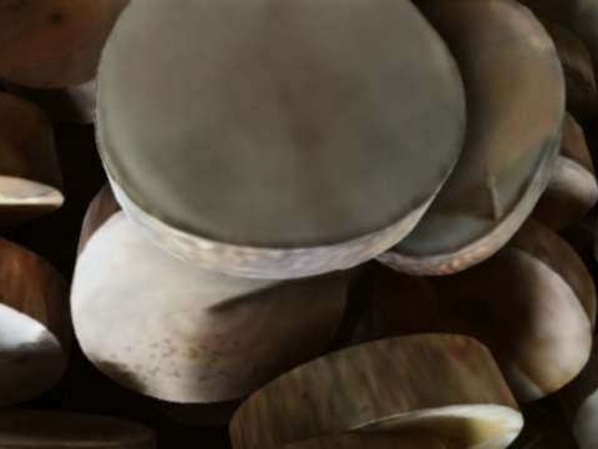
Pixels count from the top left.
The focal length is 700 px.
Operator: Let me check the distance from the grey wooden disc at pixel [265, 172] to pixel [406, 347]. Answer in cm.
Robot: 5.4 centimeters.
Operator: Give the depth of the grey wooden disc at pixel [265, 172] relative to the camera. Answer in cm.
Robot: 13.5 centimeters.
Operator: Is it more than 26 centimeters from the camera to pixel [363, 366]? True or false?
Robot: False.
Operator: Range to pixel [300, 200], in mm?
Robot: 132 millimeters.
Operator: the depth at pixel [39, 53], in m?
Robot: 0.164 meters.
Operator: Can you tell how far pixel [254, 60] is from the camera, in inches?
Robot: 5.8 inches.
